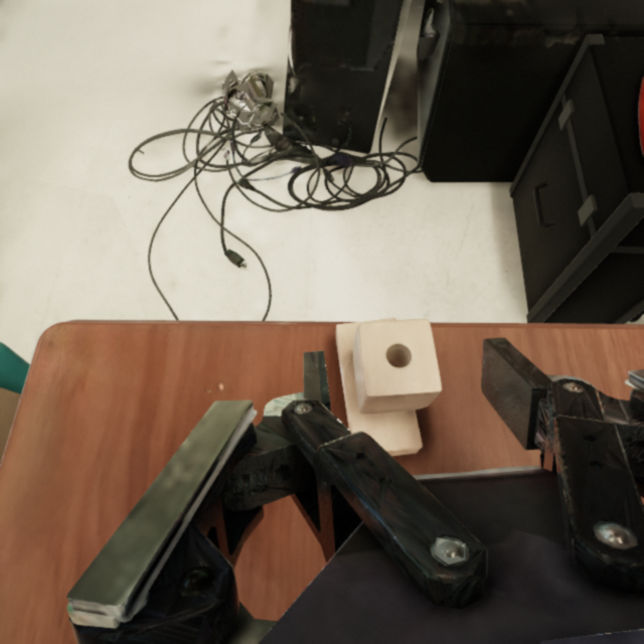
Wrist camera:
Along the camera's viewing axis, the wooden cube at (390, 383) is 175 millimetres out.
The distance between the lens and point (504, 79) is 942 millimetres.
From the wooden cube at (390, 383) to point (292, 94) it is 1141 millimetres.
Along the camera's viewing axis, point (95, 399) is 221 millimetres out.
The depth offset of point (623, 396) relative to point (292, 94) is -936 millimetres.
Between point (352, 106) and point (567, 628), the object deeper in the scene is point (352, 106).
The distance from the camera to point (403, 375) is 177 millimetres.
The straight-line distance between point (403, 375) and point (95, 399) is 145 millimetres.
